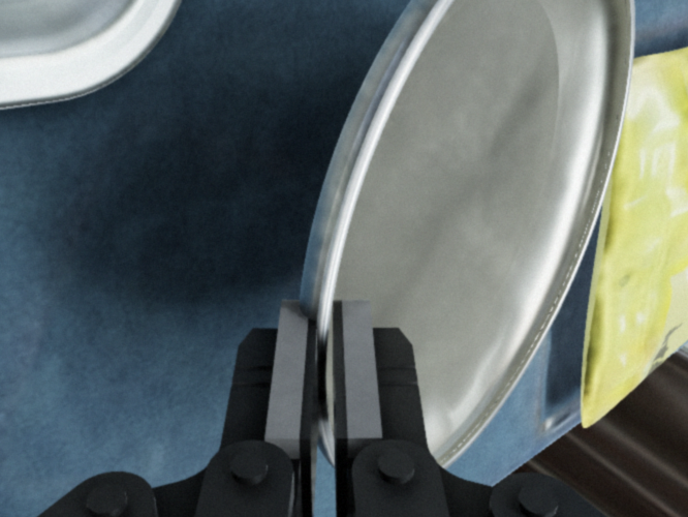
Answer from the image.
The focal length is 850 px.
Operator: What's the z-distance of the spot at (503, 516) from the camera?
Robot: 109 mm
Operator: Where along the depth axis is the spot at (661, 317), counting from the camera?
Robot: 383 mm
Operator: Give me the direct distance from the spot at (353, 333) to the spot at (661, 317).
Robot: 279 mm
Operator: Depth-wise, the spot at (104, 218) or the spot at (410, 26): which comes first?
Robot: the spot at (410, 26)
Operator: From where this photo was taken, how far away is the spot at (452, 516)?
Robot: 115 mm
